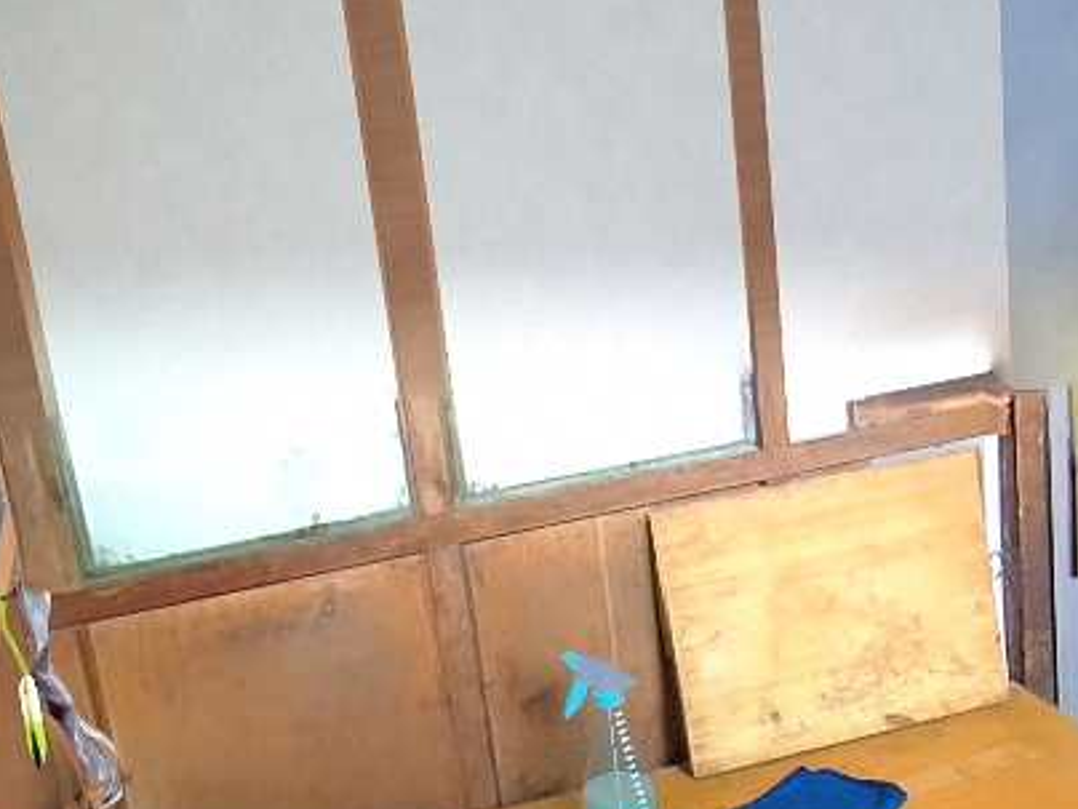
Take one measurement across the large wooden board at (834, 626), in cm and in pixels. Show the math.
True size ~ 29.9 cm
Edges: (805, 480), (857, 736)
Size in the image = sqrt((857 - 805)**2 + (736 - 480)**2) = 261 px
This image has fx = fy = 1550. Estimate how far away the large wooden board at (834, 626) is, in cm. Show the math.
Depth = focal length * true size / size in the image = 1550 * 29.9 / 261 = 177.6 cm
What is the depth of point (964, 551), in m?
1.79
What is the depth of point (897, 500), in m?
1.77
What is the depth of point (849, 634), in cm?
175.8
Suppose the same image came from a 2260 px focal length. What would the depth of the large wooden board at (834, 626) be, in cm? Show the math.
Depth = focal length * true size / size in the image = 2260 * 29.9 / 261 = 258.9 cm
